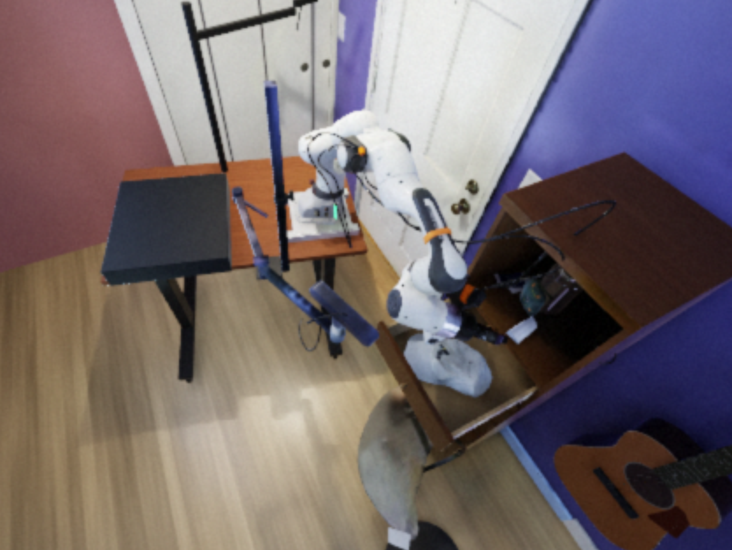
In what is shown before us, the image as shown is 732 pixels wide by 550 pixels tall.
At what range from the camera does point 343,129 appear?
1.13 m

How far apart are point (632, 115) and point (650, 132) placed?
0.06m

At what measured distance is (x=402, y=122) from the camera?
1.93 m

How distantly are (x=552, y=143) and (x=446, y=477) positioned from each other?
5.115 feet

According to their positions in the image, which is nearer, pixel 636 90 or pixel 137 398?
pixel 636 90

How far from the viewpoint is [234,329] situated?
87.38 inches

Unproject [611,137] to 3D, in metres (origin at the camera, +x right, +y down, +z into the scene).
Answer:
(0.653, -0.375, 1.084)

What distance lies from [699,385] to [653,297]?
0.56 m

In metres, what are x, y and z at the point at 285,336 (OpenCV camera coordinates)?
(-0.497, 0.355, 2.236)

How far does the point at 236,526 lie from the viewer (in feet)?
5.58

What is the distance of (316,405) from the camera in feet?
6.69

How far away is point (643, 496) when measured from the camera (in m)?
1.24

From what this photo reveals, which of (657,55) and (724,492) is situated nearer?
(657,55)

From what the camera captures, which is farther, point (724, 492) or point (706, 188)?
point (724, 492)

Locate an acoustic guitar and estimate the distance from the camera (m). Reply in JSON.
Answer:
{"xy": [660, 485], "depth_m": 1.182}

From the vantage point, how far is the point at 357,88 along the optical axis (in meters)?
2.18

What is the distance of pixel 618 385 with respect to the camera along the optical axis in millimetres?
1364

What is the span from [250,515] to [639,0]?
7.276ft
